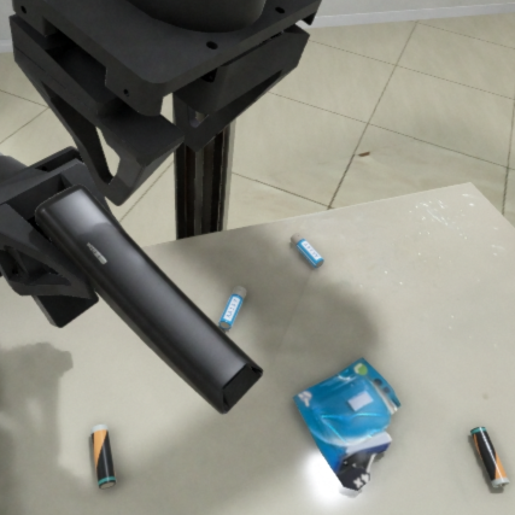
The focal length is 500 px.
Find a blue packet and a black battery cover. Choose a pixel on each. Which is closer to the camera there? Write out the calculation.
Blue packet: at (349, 422), depth ≈ 44.5 cm
Black battery cover: at (74, 221), depth ≈ 29.2 cm
Compare the depths: 29.2 < 44.5
Answer: black battery cover
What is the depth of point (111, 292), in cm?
28.5
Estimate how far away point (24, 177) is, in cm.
33.7
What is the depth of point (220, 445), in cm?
43.4
